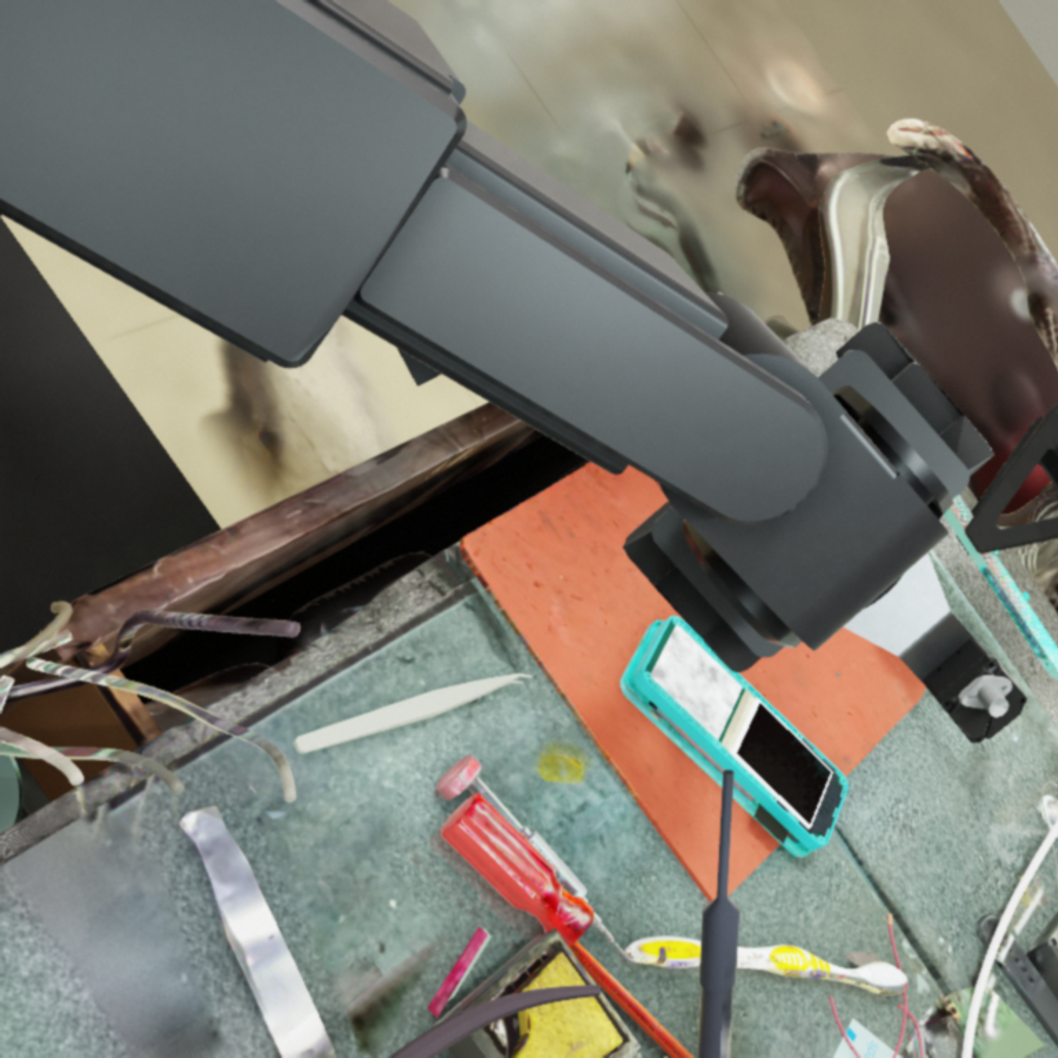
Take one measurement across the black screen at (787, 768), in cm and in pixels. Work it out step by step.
Real size ≈ 5.4 cm
Opposite edges: (742, 724), (820, 800)
Apparent size = sqrt((820 - 742)^2 + (800 - 724)^2) = 109 px
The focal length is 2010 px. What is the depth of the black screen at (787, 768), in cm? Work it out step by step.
Distance = focal length * real size / apparent size = 2010 * 5.4 / 109 = 99.6 cm
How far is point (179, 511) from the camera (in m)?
1.48
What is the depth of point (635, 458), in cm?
57.0
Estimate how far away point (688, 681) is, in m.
0.94
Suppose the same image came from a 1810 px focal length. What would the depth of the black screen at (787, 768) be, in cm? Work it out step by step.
Distance = focal length * real size / apparent size = 1810 * 5.4 / 109 = 89.7 cm
